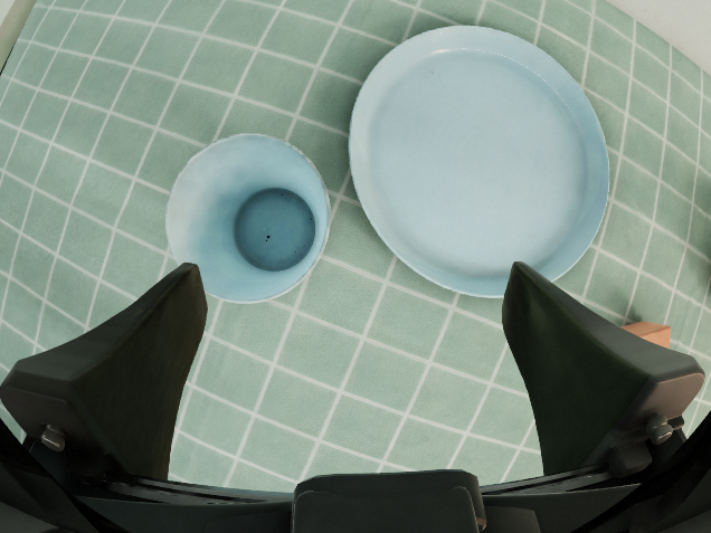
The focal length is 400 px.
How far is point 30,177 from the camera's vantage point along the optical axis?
9.49 inches

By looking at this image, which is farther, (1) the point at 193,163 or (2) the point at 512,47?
(2) the point at 512,47

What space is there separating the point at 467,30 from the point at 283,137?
0.481 ft

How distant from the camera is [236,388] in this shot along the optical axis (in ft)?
0.821

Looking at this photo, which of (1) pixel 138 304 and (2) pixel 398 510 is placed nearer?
(2) pixel 398 510

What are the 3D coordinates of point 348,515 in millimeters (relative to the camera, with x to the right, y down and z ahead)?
(0, 24, 33)

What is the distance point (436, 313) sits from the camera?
0.253m

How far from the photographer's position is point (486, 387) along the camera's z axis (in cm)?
25.5

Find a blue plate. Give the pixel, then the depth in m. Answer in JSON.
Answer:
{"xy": [524, 187], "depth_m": 0.249}

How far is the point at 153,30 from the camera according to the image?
0.243m

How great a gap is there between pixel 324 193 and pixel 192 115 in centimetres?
14.5

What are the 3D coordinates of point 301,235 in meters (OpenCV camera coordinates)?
(-0.034, -0.019, 0.247)

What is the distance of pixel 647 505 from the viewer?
0.43 inches

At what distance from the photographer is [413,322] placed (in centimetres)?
25.3

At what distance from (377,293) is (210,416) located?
0.465 ft

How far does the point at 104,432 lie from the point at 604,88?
35.9 centimetres

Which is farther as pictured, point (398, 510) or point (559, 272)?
point (559, 272)

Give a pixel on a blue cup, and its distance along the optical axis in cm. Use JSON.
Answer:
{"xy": [264, 246], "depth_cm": 24.6}

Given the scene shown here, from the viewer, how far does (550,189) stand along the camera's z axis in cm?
24.9
